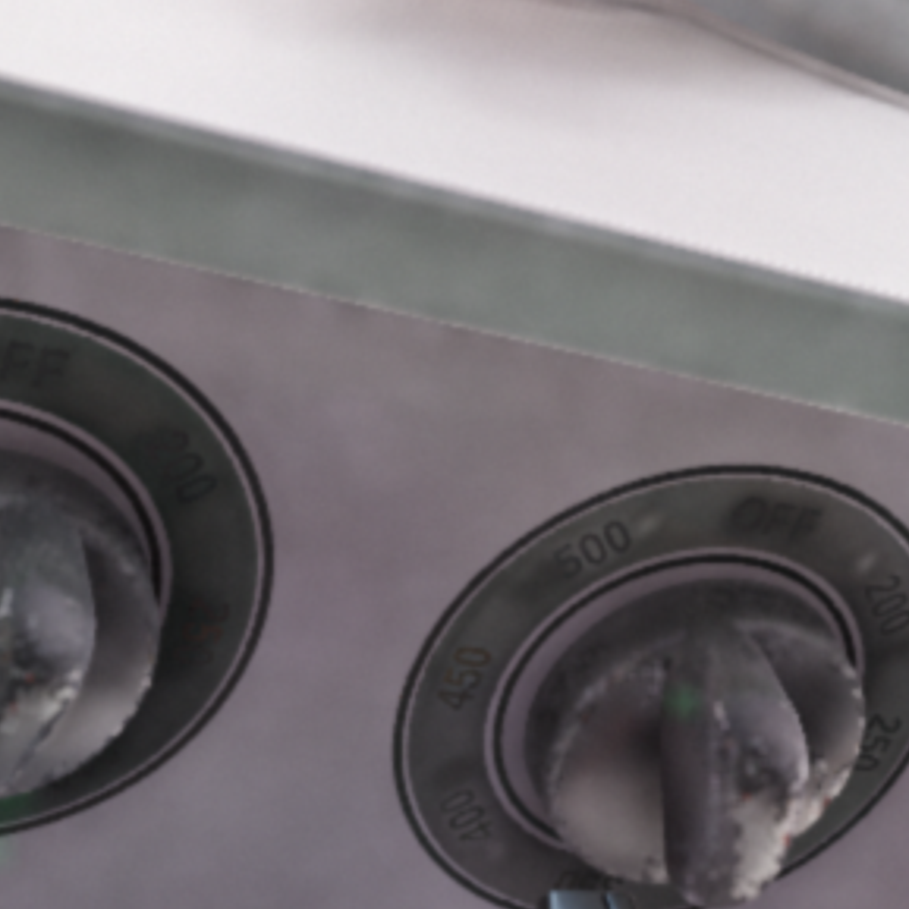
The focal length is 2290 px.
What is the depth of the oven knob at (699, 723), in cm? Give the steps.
Physical size ~ 3.4 cm
Edge pixels: (594, 864), (796, 594)
Size in the image = sqrt((796 - 594)**2 + (864 - 594)**2) = 337 px
Depth = focal length * physical size / size in the image = 2290 * 3.4 / 337 = 23.1 cm
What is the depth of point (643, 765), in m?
0.221
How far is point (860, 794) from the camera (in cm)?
24.7
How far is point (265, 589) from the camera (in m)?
0.211
